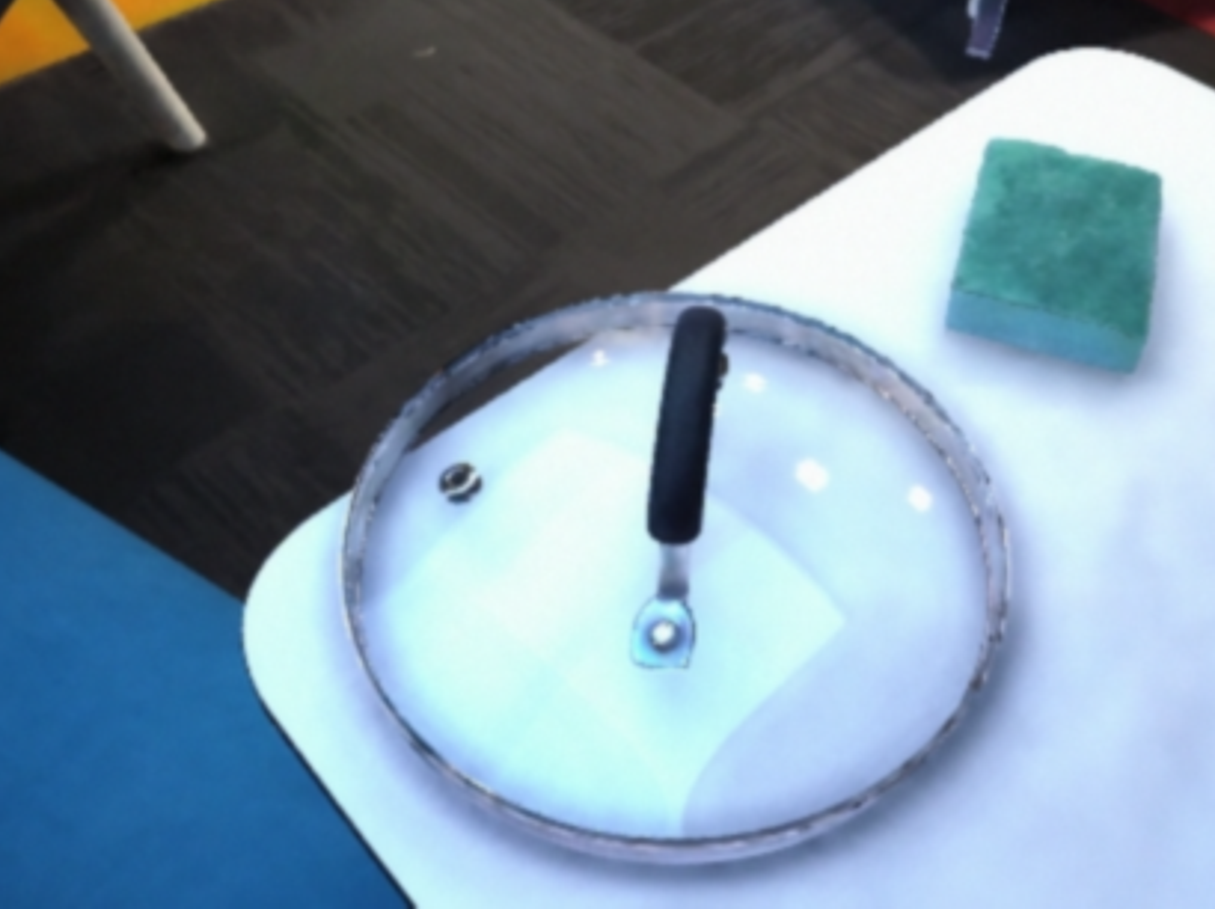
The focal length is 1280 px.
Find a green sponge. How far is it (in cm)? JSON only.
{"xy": [1047, 233], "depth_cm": 40.8}
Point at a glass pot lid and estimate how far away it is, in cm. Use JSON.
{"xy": [595, 521], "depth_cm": 30.7}
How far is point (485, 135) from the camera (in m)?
1.424
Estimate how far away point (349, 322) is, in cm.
122.0
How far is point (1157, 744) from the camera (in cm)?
31.2
